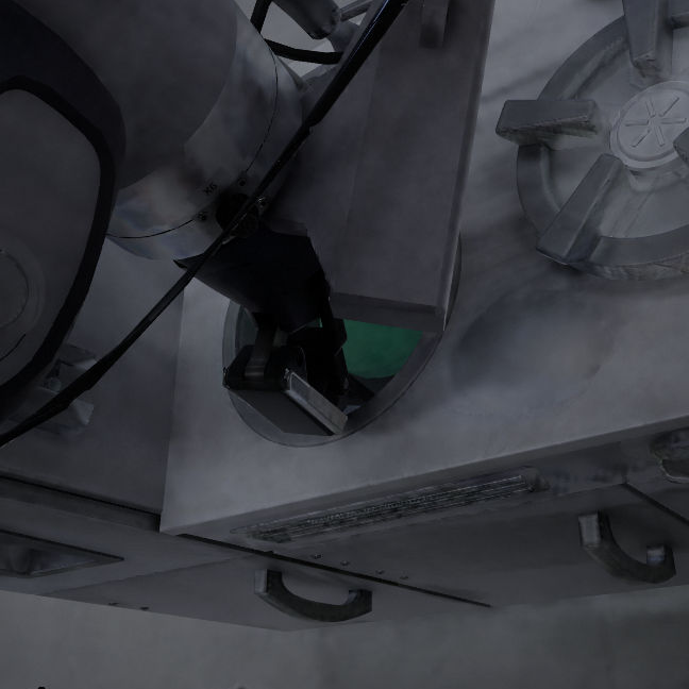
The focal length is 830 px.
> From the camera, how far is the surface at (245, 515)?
~441 mm
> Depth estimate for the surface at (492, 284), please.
~387 mm
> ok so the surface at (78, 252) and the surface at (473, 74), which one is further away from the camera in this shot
the surface at (473, 74)
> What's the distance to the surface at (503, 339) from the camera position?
~372 mm
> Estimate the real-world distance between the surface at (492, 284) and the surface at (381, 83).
~138 mm
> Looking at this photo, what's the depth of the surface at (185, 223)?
~269 mm
